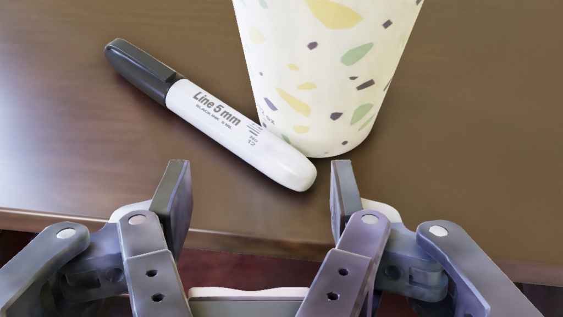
Find the distance between the spot at pixel (259, 74) and the camera. (Unit: cm)
21.4 cm

Which is nearer to us in this shot, the white marker seen at (228, 127) or the spot at pixel (255, 59)?
the spot at pixel (255, 59)

Let me know the depth of the spot at pixel (133, 37). (Unit: cm)
30.0 cm

Which one is farther, camera-wise: the spot at pixel (409, 261) or the spot at pixel (178, 134)?
the spot at pixel (178, 134)

